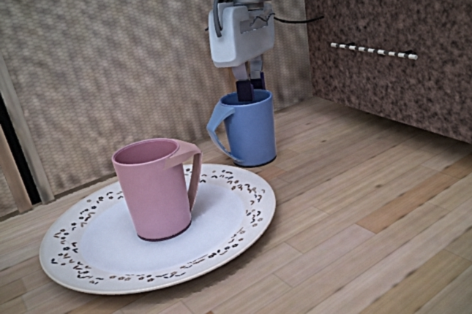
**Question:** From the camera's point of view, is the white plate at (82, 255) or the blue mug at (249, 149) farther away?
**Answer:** The blue mug

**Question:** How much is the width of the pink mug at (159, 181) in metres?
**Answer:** 0.09 metres

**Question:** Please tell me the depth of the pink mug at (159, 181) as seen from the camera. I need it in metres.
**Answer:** 0.49 metres

